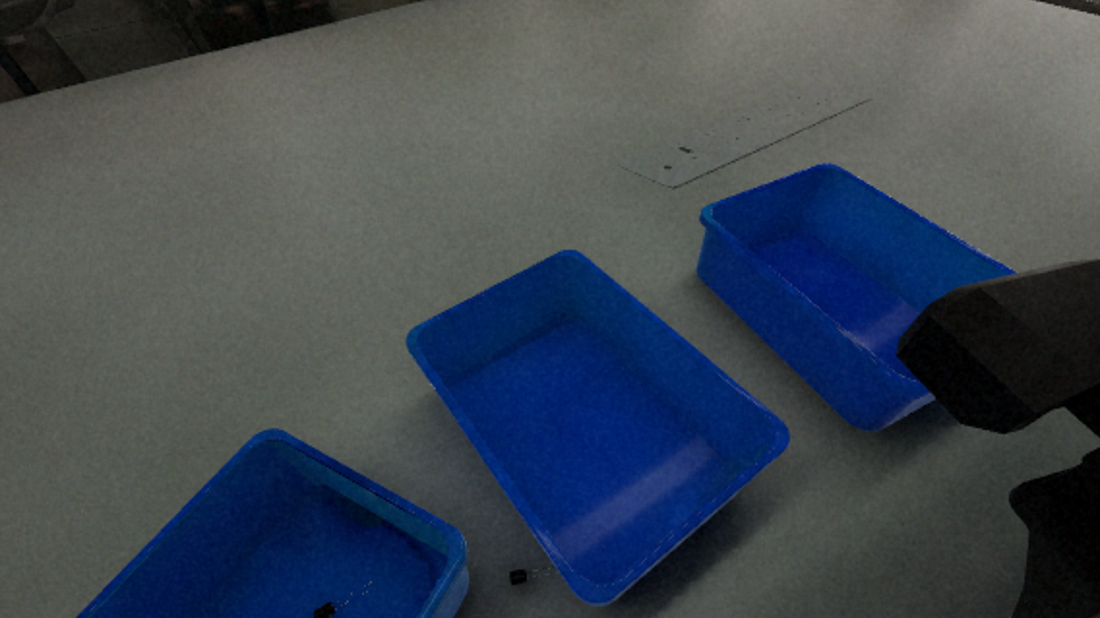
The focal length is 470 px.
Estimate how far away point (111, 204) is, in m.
0.450
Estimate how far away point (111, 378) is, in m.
0.319
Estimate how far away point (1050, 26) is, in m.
0.611
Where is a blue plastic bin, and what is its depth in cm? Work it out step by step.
Location: (640, 425)
Edge pixels: (487, 288), (697, 529)
Apparent size = sqrt((697 - 487)^2 + (529 - 288)^2) = 320 px
True size ≈ 17.0 cm
Distance = focal length * true size / apparent size = 470 * 17.0 / 320 = 25.0 cm
